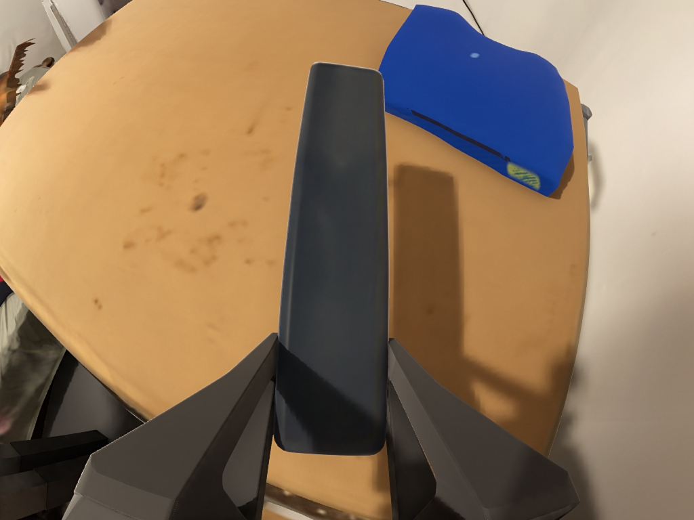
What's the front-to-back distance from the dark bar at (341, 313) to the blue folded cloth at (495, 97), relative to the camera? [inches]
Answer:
by 4 in
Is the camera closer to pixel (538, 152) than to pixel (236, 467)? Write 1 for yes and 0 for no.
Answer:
0
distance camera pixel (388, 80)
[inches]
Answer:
9 in.
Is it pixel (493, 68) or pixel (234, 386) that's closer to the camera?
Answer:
pixel (234, 386)
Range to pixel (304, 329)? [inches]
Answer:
Maybe 4 in.
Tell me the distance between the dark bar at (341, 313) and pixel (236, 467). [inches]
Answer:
It's about 2 in.
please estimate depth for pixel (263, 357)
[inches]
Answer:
I'd estimate 3 in.
